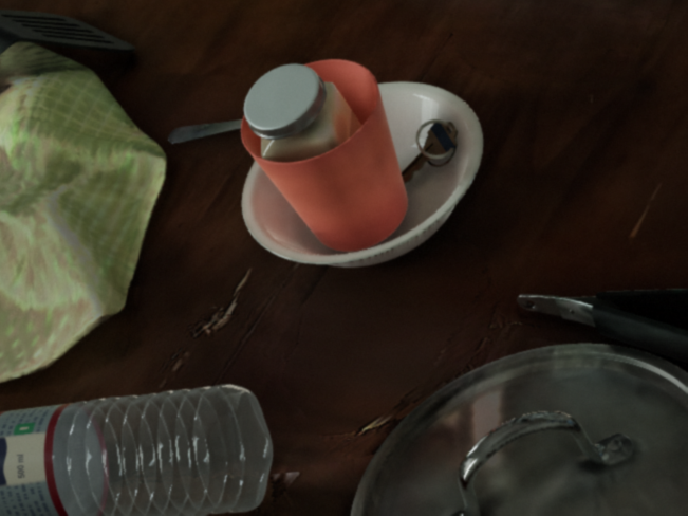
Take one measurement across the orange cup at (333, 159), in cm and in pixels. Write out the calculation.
Real span ≈ 6.9 cm
Edges: (285, 198), (386, 118)
Span in pixels = √((386 - 285)² + (198 - 118)²) = 129 px
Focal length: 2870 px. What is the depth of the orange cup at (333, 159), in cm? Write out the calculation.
Depth = focal length · real span / span in pixels = 2870 · 6.9 / 129 = 153.5 cm
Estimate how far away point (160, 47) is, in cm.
175.9
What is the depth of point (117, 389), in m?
1.545
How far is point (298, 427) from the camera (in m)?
1.476
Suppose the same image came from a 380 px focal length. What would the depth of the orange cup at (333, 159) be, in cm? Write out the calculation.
Depth = focal length · real span / span in pixels = 380 · 6.9 / 129 = 20.3 cm
